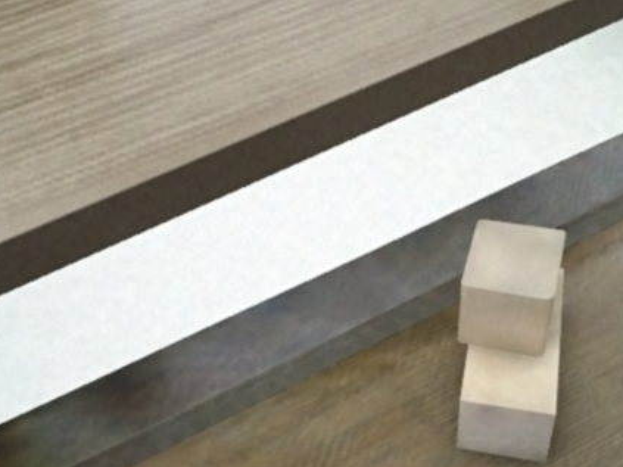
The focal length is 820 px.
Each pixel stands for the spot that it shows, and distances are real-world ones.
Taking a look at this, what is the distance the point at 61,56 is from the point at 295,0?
6.7 cm

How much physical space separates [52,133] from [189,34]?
1.97 inches

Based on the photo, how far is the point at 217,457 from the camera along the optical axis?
28.2 centimetres

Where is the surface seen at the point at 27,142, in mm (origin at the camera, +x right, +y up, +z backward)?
(-68, 22, -196)

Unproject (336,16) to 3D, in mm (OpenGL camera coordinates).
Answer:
(7, 59, -224)

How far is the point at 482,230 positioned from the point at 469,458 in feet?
0.252

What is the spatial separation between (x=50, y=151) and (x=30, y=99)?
25mm

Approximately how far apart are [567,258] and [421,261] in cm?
5.9

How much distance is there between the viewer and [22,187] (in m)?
0.183

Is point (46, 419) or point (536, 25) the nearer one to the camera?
point (536, 25)

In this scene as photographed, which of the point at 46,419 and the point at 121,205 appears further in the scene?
the point at 46,419

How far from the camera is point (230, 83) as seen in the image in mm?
205

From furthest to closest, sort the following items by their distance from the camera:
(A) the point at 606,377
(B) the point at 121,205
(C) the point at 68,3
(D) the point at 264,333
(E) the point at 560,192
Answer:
(E) the point at 560,192 → (D) the point at 264,333 → (A) the point at 606,377 → (C) the point at 68,3 → (B) the point at 121,205

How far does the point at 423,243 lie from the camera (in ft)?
1.135

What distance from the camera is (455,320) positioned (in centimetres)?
31.5

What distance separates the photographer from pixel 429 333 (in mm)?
312

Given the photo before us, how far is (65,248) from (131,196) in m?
0.019

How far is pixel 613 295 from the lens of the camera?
0.317m

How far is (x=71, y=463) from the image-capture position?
28.5cm

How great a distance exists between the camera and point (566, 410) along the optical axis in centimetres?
28.3

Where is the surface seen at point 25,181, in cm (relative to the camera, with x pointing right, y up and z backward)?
(-6.5, 1.2, -18.5)

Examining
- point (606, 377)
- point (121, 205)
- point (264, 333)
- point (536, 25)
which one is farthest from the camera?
point (264, 333)

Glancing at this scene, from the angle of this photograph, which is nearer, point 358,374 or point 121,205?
point 121,205
